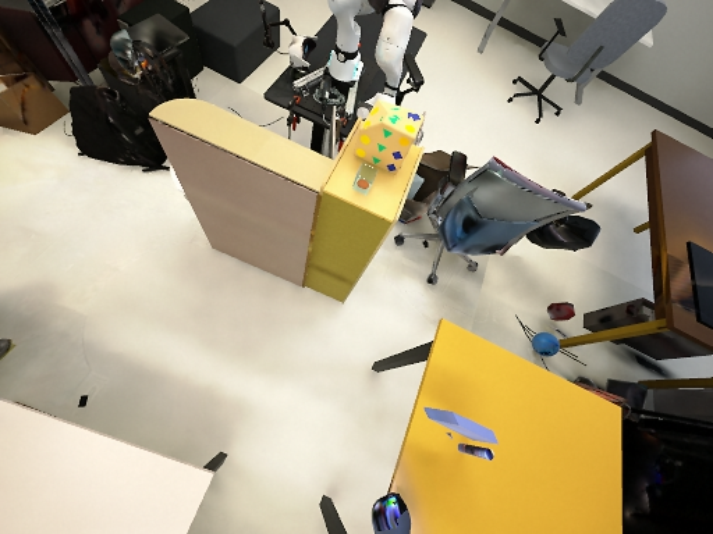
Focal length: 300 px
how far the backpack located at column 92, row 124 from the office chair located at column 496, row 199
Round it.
2.3 m

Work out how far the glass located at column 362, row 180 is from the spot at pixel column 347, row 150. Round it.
0.2 m

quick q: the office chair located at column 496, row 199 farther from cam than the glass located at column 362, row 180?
yes

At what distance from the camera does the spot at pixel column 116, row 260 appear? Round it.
1.7 m

